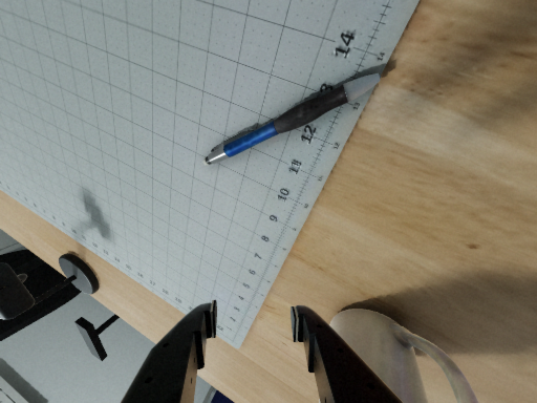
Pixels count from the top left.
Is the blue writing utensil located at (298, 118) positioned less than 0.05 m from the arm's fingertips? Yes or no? No.
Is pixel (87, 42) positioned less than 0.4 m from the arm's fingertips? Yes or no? Yes.
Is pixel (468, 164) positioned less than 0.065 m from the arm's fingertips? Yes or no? No.
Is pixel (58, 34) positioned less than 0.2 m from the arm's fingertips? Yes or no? No.
